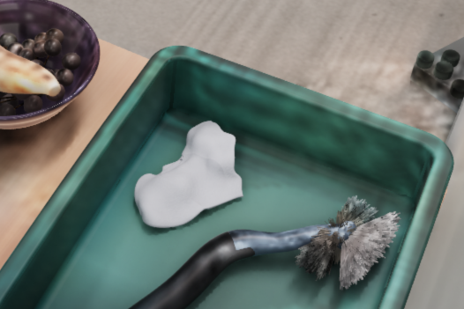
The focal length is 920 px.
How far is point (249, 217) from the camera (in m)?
0.799
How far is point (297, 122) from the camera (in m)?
0.818
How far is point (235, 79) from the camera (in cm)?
81.8
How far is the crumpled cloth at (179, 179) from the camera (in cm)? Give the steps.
Actual span ≈ 9.8 cm
Opposite edges: (135, 200), (234, 154)
Span in pixels = √((234 − 135)² + (200 − 154)²) = 109 px
Depth = focal length × actual span / span in pixels = 920 × 9.8 / 109 = 82.7 cm
